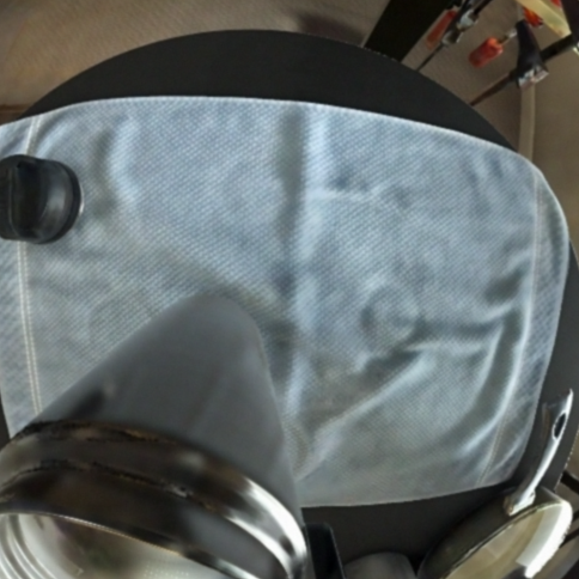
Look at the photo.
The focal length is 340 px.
Prompt: For the gripper to line up with the black lid at (52, 186), what vertical move in the tool frame is needed? Reply in plain English.
Response: Seen from the wrist camera, the black lid at (52, 186) sits off the gripper axis vertically, at 14.8 cm up.

Prompt: Shift the hand to face the frying pan at (489, 519): how much over and up or down? Reply in plain English.
Response: In the wrist camera view, aligning the jaws with the frying pan at (489, 519) takes a move of 29.6 cm right and 22.4 cm down.

Prompt: State whether the black lid at (52, 186) appears left or right of the gripper. Reply in plain English.
Response: Relative to the end effector, the black lid at (52, 186) falls on the left.

Prompt: What's the distance to the black lid at (52, 186) from the camera position? Reply in plain English.
Response: The distance between the camera and the black lid at (52, 186) comes out to 22.5 cm.

